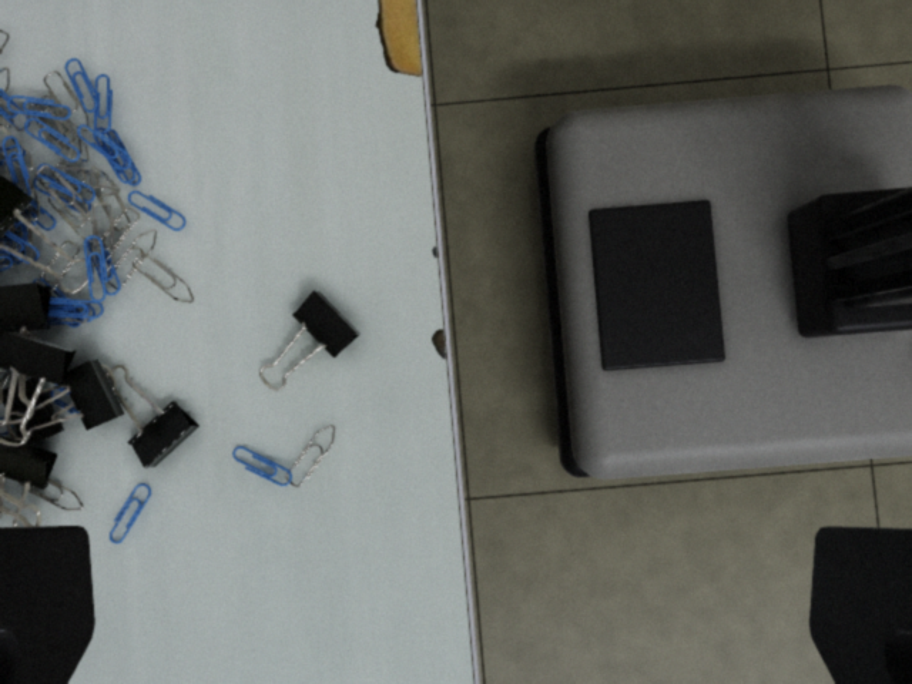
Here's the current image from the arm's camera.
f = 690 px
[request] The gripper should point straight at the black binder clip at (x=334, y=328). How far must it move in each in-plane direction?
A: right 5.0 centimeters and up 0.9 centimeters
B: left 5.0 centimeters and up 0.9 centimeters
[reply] B: left 5.0 centimeters and up 0.9 centimeters
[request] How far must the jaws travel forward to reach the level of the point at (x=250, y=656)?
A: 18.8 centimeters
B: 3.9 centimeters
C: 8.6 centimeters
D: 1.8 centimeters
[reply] A: 18.8 centimeters
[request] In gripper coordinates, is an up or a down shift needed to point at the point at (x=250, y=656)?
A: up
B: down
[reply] B: down
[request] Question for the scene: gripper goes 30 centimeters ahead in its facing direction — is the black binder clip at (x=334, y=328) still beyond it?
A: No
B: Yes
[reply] A: No
